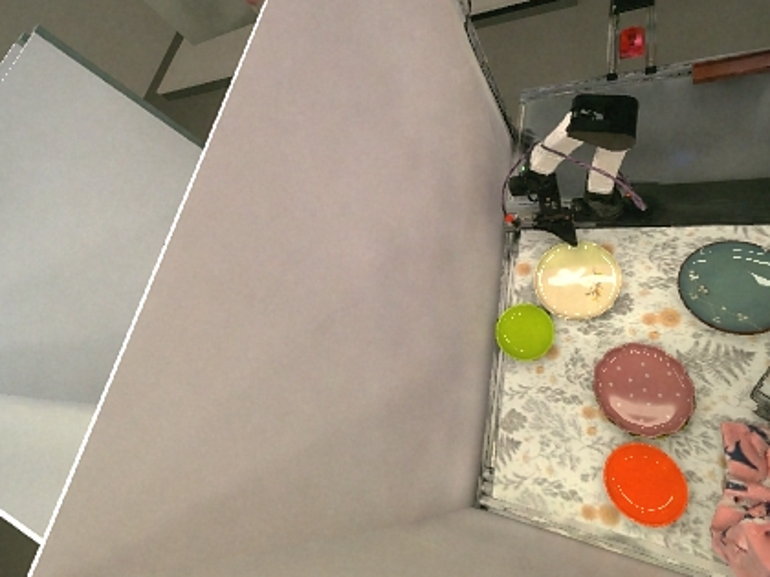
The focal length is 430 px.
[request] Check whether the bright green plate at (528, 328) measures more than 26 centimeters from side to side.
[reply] no
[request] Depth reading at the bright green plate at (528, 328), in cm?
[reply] 115.3 centimeters
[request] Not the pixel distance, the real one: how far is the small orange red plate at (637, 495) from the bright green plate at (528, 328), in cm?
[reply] 41.6 centimeters
